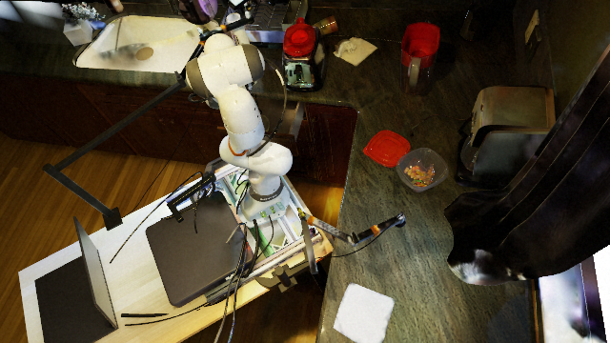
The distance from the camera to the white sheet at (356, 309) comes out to 1.27 m.
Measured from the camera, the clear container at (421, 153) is 1.47 m away.
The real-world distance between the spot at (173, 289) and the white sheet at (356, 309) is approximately 0.68 m.
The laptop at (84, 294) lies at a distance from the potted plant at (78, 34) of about 1.41 m.
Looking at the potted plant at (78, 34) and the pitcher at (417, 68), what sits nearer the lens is the pitcher.
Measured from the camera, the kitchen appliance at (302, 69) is 1.67 m away.
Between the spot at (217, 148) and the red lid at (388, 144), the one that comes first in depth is the red lid at (388, 144).
